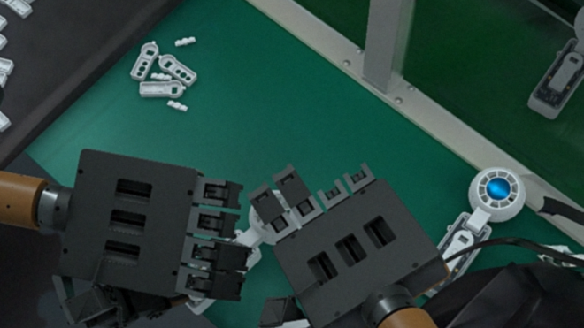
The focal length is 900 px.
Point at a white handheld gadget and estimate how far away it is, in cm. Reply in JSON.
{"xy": [491, 192], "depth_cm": 99.9}
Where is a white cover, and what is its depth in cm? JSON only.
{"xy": [150, 91], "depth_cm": 113.7}
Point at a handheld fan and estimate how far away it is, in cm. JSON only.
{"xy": [544, 93], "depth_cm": 109.5}
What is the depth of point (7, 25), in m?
1.187
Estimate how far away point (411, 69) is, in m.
1.150
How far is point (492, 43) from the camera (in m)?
1.160
